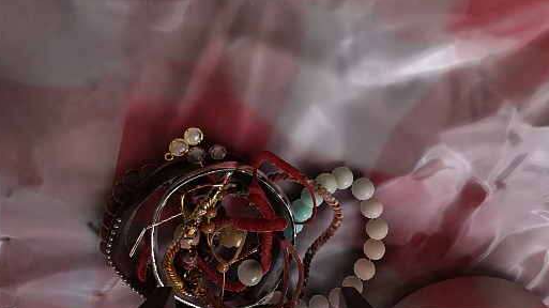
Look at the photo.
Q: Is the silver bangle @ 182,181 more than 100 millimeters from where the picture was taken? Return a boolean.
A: True
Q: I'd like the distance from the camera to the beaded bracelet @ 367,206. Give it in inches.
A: 6.9 inches
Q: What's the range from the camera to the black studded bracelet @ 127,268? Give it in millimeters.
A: 174 millimeters
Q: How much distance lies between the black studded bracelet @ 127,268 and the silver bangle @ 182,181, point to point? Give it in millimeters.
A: 53 millimeters
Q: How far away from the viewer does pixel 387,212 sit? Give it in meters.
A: 0.187 meters
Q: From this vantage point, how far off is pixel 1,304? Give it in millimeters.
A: 196 millimeters
